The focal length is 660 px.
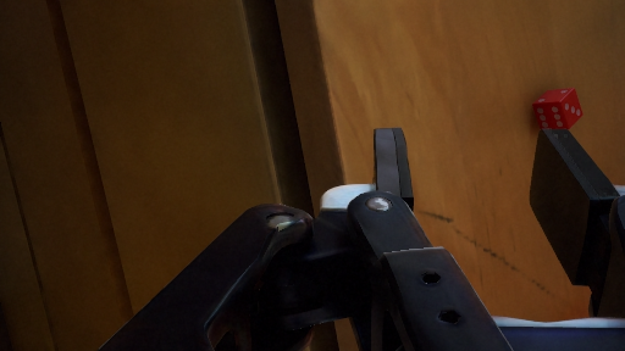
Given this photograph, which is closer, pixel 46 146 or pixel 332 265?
pixel 332 265

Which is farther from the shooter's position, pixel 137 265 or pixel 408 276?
pixel 137 265

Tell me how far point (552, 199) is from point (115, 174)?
314 mm

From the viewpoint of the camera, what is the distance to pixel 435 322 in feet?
0.29

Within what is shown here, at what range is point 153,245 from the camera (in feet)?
1.29

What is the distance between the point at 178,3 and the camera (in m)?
0.30

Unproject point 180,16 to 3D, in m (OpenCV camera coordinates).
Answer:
(-0.061, -0.073, 0.305)

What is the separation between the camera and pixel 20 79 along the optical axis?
52.9cm

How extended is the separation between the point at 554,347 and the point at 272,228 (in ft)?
0.16

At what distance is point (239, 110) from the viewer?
0.28 meters

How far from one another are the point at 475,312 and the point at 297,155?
199 mm

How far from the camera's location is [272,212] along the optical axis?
12.3cm

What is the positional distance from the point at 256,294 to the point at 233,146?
0.557 feet

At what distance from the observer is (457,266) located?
99 millimetres

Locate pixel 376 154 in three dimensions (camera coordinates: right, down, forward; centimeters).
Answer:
(1.5, -0.5, 15.1)

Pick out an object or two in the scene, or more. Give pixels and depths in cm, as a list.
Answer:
- red dice (560,107): 30.0 cm

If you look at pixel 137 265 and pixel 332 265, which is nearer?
pixel 332 265

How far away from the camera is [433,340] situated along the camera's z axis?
0.09 metres
